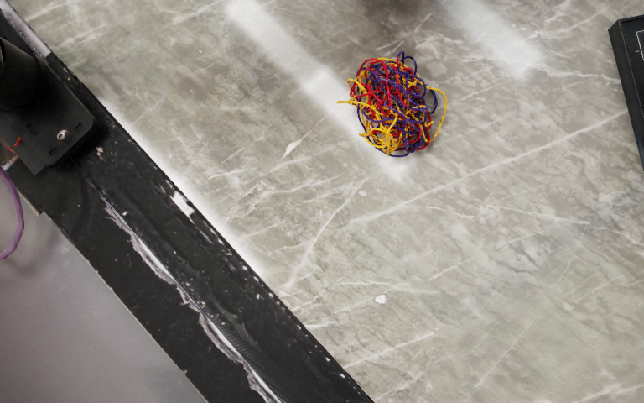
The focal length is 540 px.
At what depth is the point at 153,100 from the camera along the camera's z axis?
23.17 inches

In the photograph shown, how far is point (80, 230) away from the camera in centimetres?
57.2

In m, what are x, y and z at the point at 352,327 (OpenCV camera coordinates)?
(0.030, 0.123, 0.531)

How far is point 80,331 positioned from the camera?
558 mm

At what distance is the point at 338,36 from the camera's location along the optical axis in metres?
0.573

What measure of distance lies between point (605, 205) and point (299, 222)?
0.295 meters

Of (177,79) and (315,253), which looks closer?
(315,253)

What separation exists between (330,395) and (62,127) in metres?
0.384

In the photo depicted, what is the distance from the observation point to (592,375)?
0.499m

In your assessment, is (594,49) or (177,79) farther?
(177,79)

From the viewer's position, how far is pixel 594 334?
504 mm

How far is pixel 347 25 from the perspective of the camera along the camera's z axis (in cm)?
57.3

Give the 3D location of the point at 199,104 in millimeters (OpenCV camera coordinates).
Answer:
(-131, -103, 581)

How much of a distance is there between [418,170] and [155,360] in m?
0.325

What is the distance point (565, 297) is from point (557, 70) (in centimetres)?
22.2

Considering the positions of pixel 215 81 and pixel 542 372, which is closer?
pixel 542 372

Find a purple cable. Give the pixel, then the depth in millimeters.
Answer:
(402,89), 491 millimeters

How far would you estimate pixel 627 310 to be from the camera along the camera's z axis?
1.650 ft
